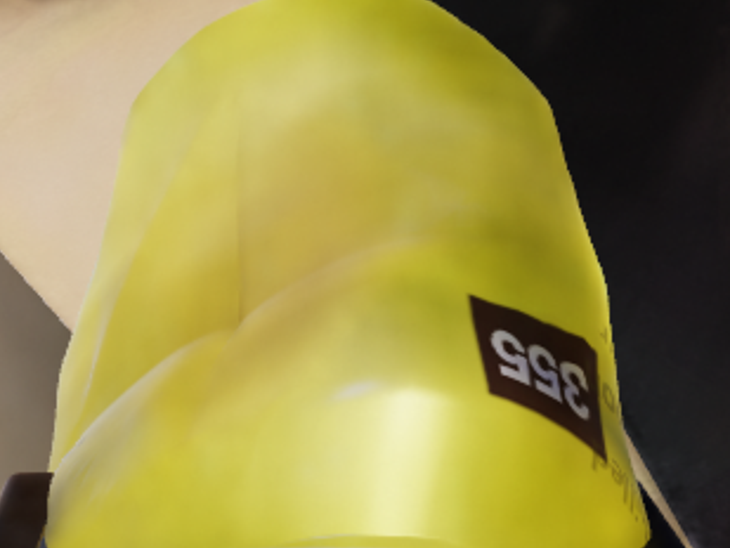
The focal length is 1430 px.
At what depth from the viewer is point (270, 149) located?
0.18 metres

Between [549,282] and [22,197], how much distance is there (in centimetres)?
26.0

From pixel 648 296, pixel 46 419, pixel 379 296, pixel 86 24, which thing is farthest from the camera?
pixel 46 419

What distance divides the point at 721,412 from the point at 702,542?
5.2cm

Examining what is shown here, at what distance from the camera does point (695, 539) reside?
1.524 ft

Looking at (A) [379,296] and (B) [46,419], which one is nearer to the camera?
(A) [379,296]

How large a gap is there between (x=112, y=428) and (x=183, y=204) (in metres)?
0.04

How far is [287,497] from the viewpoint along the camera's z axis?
0.410 ft

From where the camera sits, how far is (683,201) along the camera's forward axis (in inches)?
15.52

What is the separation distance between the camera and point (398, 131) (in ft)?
0.56

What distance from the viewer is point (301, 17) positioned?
202 millimetres

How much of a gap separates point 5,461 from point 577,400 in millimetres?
888

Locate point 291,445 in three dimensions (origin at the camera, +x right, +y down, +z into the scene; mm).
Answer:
(-7, 15, 127)

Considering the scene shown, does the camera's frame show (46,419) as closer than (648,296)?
No

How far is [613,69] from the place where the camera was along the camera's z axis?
37.1 centimetres

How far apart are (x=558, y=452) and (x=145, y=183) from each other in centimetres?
8.2

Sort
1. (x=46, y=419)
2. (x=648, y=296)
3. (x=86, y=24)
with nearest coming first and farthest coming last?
(x=86, y=24) < (x=648, y=296) < (x=46, y=419)

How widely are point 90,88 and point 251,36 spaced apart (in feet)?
0.57

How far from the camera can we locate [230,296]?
166 millimetres

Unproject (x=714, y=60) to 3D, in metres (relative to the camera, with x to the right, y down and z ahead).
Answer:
(0.089, -0.055, 0.371)

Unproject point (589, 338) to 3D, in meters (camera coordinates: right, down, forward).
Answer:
(0.023, 0.007, 0.149)

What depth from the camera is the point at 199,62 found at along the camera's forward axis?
0.672 feet
